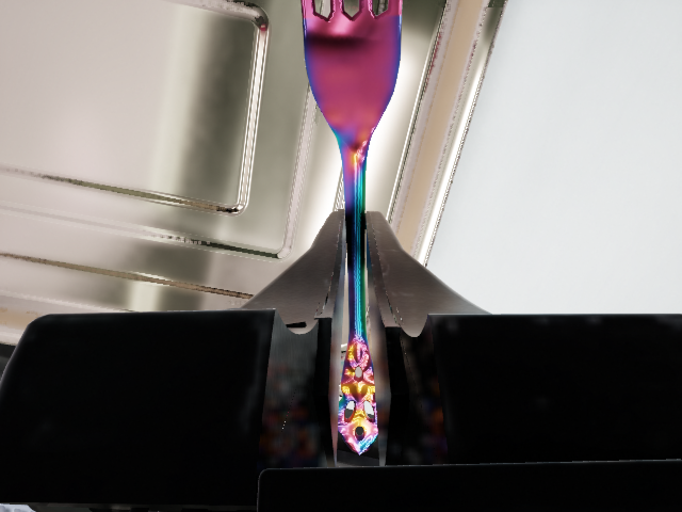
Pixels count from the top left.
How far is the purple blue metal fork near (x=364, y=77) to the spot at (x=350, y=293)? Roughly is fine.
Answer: 7 centimeters
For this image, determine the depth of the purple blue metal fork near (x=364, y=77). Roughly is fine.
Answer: 13 centimeters
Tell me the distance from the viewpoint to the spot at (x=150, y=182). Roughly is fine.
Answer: 22 centimeters
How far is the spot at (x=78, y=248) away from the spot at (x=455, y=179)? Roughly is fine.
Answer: 18 centimeters
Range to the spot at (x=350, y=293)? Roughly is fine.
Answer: 16 centimeters
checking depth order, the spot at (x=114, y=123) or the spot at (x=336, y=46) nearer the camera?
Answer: the spot at (x=336, y=46)
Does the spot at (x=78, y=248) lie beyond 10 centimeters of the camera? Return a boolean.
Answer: true
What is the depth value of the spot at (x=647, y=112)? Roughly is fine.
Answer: 21 centimeters
